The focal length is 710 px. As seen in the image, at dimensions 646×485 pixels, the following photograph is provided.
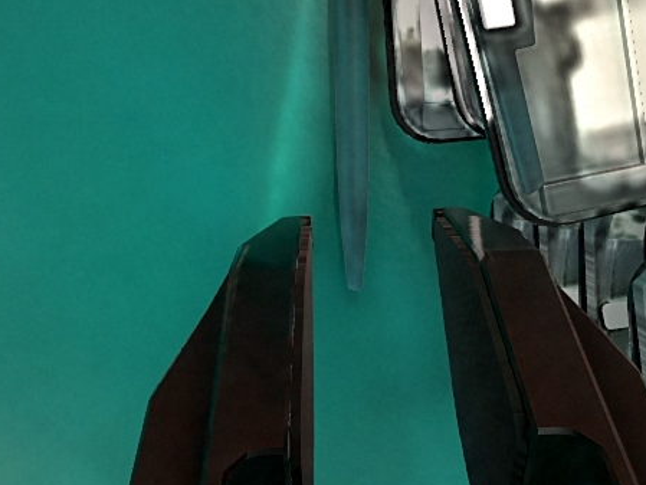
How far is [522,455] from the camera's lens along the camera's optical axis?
62 mm

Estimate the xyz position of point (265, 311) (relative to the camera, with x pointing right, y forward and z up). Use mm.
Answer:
(-6, 74, -7)

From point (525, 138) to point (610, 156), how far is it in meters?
0.015

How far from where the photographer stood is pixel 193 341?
0.080 m

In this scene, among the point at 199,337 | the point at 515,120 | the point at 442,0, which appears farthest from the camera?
the point at 442,0

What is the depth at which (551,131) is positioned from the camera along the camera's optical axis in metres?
0.109

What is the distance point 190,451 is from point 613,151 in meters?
0.080

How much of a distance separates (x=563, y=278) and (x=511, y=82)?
0.048 meters

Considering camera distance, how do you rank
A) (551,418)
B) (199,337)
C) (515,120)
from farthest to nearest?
(515,120)
(199,337)
(551,418)

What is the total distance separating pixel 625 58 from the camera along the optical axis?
0.107m

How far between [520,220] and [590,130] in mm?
34

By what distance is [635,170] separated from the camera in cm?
10.9

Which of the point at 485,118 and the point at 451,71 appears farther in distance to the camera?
the point at 451,71

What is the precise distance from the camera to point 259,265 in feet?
0.266

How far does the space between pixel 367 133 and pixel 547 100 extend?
4.1 cm

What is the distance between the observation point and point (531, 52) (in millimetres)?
106

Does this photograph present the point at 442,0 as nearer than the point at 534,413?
No

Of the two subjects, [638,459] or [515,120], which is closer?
[638,459]

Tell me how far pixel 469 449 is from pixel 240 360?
0.034 m

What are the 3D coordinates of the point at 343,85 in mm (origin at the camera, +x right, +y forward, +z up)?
(4, 136, 30)

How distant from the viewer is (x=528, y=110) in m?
0.108

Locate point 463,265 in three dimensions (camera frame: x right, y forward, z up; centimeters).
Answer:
(1.7, 8.3, -0.3)

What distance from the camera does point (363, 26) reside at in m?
0.134
